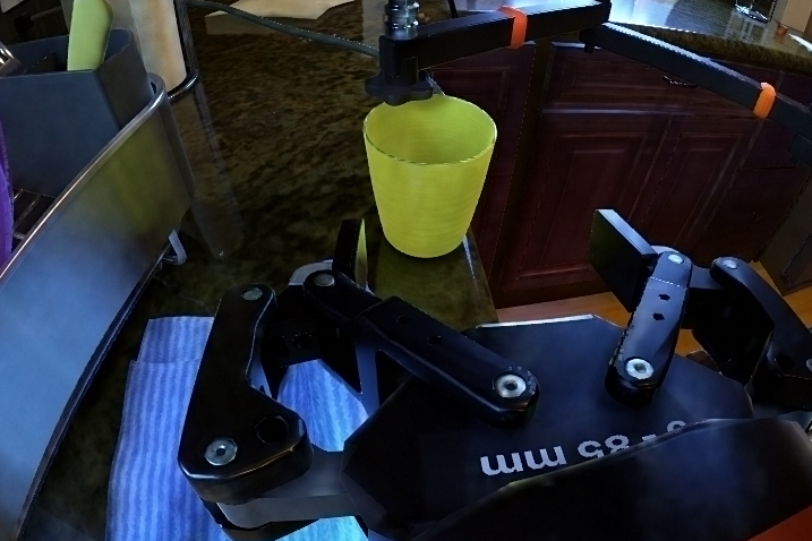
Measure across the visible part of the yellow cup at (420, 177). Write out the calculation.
Physical size ≈ 6.6 cm
Opposite edges: (372, 185), (487, 167)
Size in pixels = √((487 - 372)² + (185 - 167)²) = 116 px
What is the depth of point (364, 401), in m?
0.103
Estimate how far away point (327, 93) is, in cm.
44.6
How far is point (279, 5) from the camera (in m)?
0.640
